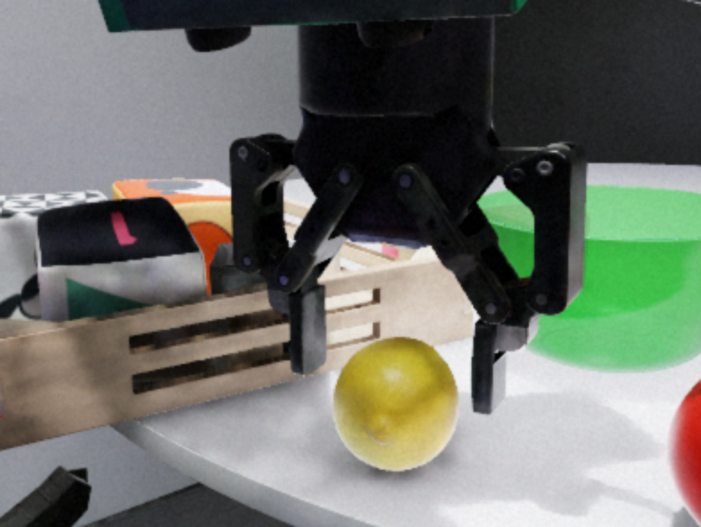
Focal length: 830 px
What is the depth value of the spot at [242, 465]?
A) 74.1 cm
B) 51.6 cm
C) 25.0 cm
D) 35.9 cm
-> D
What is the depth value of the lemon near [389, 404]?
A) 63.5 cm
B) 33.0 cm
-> B
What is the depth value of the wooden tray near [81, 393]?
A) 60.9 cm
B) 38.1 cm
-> B
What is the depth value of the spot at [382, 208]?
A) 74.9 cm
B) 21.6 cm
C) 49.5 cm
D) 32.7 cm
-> D
